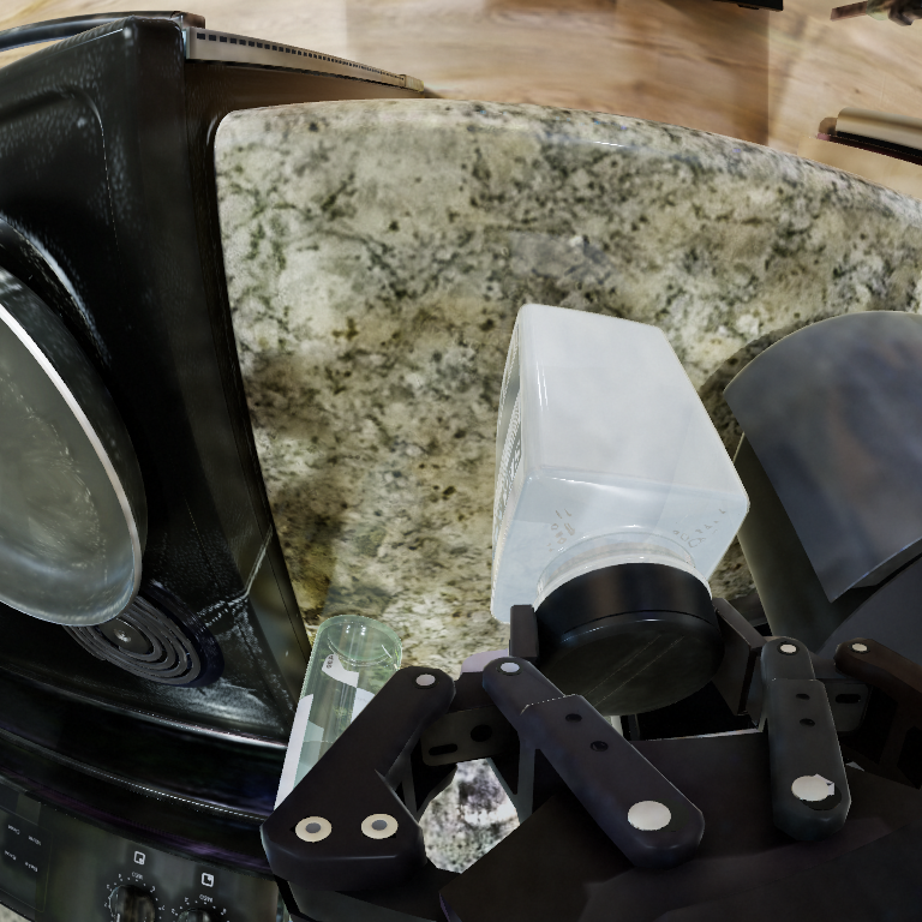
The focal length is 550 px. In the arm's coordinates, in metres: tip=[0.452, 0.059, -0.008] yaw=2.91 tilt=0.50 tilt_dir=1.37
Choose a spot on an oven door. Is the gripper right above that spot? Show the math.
Oven door: pixel (306, 60)
Where the gripper would land: (589, 475)
Gap right in the image ≈ -0.177 m
Gap up in the image ≈ 0.194 m
Image right, in the arm's axes = (cos(yaw), sin(yaw)) = (cos(2.91), sin(2.91)) = (-0.973, 0.230)
Image up, in the arm's axes = (-sin(yaw), cos(yaw)) = (-0.230, -0.973)
Move = gap right × image right + gap up × image up = -0.177 × (-0.973, 0.230) + 0.194 × (-0.230, -0.973) = (0.128, -0.229) m
Target = tip + move = (0.452, 0.059) + (0.128, -0.229) = (0.580, -0.170) m
Length of the move = √(0.128² + (-0.229)²) = 0.262 m
Lined up (within 0.02 m)? 0.262 ≥ 0.02, so no
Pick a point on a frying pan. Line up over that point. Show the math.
Frying pan: pixel (13, 470)
Where the gripper would land: (589, 475)
Gap right in the image ≈ -0.352 m
Gap up in the image ≈ -0.012 m
Image right, in the arm's axes = (cos(yaw), sin(yaw)) = (cos(2.91), sin(2.91)) = (-0.973, 0.230)
Image up, in the arm's axes = (-sin(yaw), cos(yaw)) = (-0.230, -0.973)
Move = gap right × image right + gap up × image up = -0.352 × (-0.973, 0.230) + (-0.012) × (-0.230, -0.973) = (0.345, -0.069) m
Target = tip + move = (0.452, 0.059) + (0.345, -0.069) = (0.797, -0.010) m
Length of the move = √(0.345² + (-0.069)²) = 0.352 m
Lined up to begin with (within 0.02 m)? 0.352 ≥ 0.02, so no
